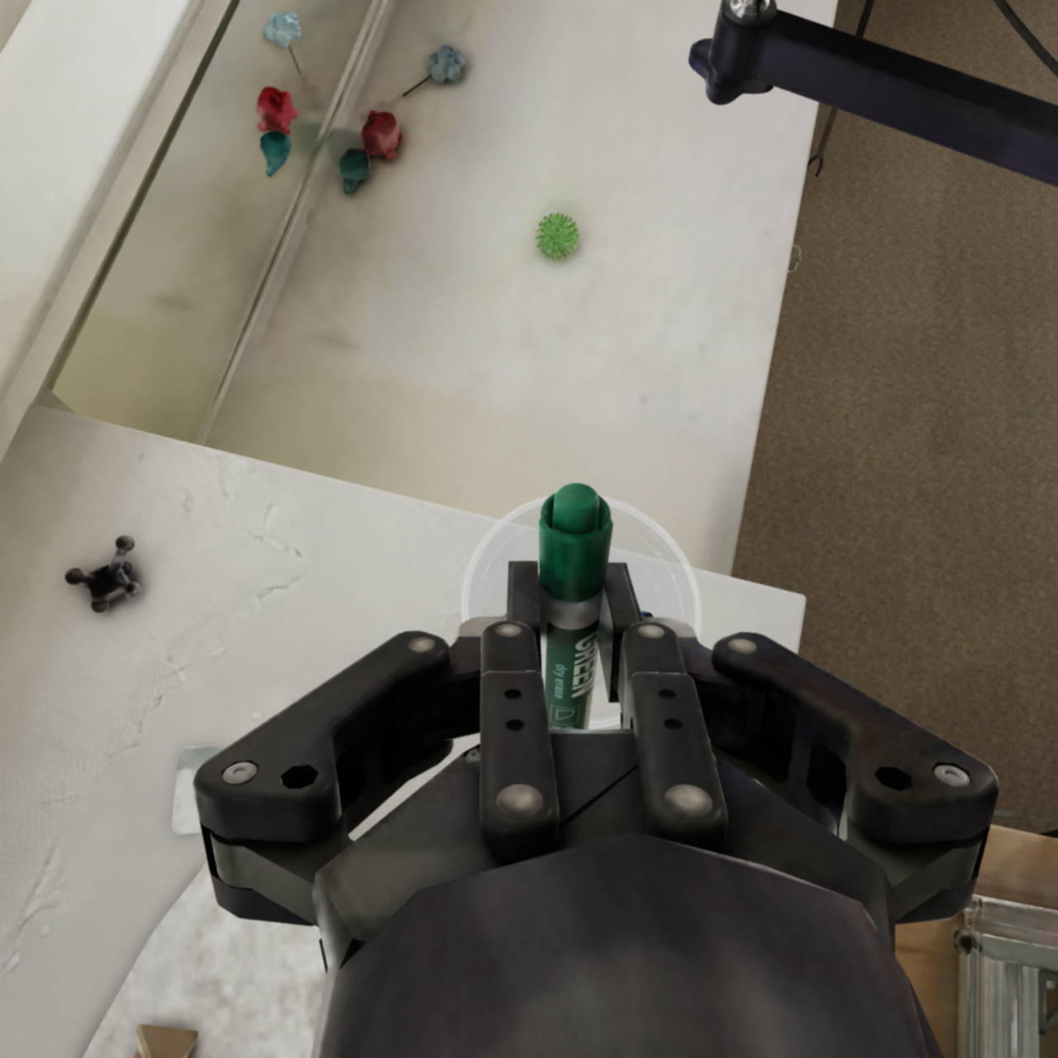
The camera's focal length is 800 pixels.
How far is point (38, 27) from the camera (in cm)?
44.6
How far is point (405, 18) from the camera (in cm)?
82.8
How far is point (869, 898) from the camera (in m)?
0.111
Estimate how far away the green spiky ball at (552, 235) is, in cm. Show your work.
Physical span ≈ 3.8 cm
Endpoints: (535, 238), (577, 233)
Span in pixels = √((577 − 535)² + (238 − 233)²) = 42 px
Distance = focal length × physical span ÷ span in pixels = 800 × 3.8 ÷ 42 = 72.4 cm
